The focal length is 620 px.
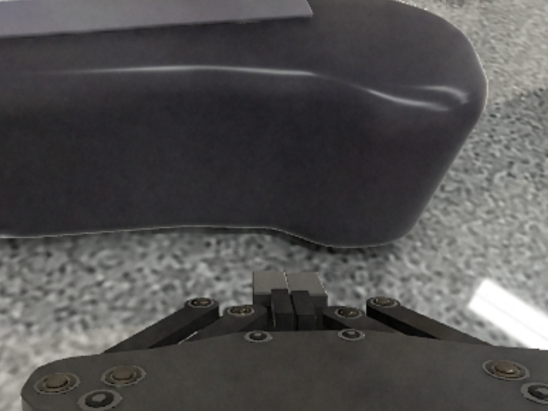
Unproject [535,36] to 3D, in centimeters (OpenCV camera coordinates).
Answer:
(13.3, -8.7, 33.0)

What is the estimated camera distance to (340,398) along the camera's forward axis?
9.0cm

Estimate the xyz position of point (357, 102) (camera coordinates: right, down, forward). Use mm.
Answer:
(22, -28, 171)

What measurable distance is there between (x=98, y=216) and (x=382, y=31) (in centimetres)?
10.5

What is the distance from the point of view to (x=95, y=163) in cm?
18.0

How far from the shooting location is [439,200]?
0.826 feet

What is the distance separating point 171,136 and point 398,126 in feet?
0.209

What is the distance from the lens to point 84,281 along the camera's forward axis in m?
0.205

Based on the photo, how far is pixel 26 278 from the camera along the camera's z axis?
0.202 meters

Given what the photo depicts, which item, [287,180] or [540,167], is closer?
[287,180]

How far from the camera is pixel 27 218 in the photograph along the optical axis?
194mm

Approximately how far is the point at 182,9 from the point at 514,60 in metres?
0.201

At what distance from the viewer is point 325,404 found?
0.088m

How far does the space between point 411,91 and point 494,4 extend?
0.202m

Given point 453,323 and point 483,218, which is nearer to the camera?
point 453,323

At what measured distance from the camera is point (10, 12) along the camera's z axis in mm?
163

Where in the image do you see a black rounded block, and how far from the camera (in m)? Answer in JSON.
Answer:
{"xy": [134, 107], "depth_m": 0.165}

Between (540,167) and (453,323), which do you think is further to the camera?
(540,167)
